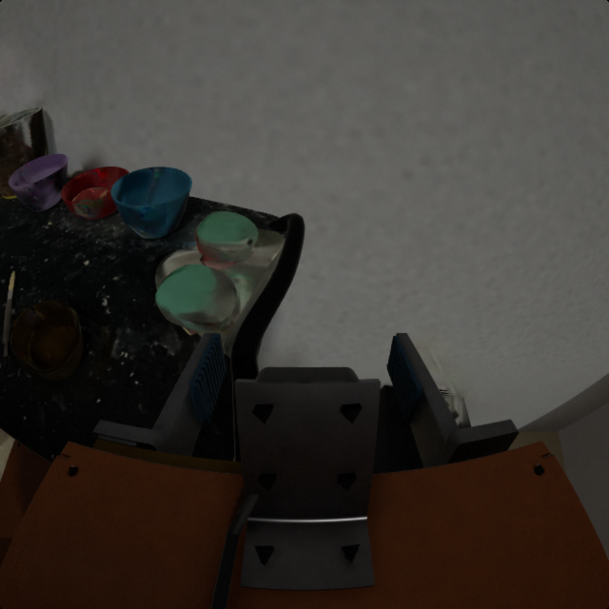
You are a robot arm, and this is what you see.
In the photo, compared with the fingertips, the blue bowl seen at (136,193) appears higher.
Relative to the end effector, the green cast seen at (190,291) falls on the left.
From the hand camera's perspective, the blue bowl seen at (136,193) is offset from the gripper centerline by 73 millimeters up.
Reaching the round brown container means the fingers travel 257 millimeters left, 41 millimeters down and 50 millimeters forward.
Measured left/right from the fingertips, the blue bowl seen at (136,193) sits 236 millimeters left.
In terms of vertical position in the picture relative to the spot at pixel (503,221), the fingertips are further down.
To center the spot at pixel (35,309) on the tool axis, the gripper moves 278 millimeters left and 11 millimeters down.
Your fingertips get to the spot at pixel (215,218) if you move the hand 96 millimeters left, 39 millimeters up and 182 millimeters forward.
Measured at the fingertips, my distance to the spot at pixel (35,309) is 286 millimeters.
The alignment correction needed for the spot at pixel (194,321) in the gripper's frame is 87 millimeters left and 20 millimeters down.
